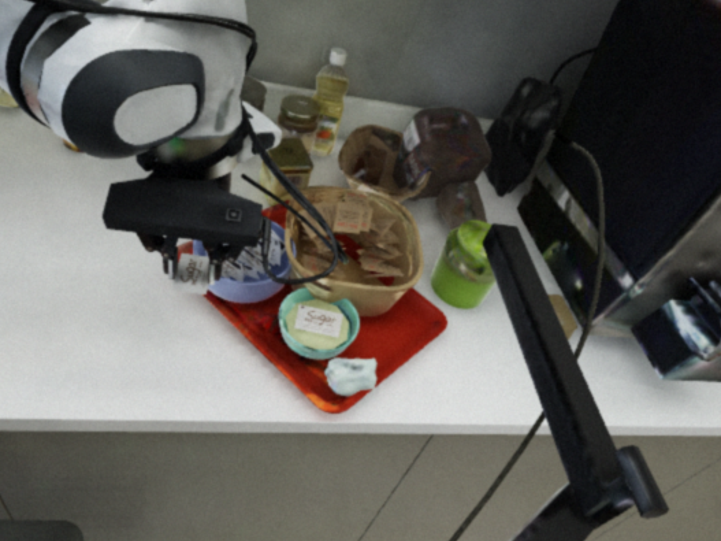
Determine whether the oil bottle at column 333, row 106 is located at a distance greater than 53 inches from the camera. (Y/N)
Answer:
N
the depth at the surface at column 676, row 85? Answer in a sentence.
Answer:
The depth of the surface at column 676, row 85 is 29.1 inches.
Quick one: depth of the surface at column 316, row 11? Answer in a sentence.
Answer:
The camera's distance to the surface at column 316, row 11 comes out to 38.0 inches.
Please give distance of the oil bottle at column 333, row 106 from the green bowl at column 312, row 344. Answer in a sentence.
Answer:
The estimated distance from the green bowl at column 312, row 344 to the oil bottle at column 333, row 106 is 19.6 inches.
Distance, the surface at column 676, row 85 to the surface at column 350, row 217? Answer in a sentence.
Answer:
Between the surface at column 676, row 85 and the surface at column 350, row 217, the distance is 19.3 inches.
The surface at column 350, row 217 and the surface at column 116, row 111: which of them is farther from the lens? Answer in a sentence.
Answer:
Out of the surface at column 350, row 217 and the surface at column 116, row 111, the one further from the camera is the surface at column 350, row 217.
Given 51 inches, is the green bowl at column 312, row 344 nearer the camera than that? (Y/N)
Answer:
Y
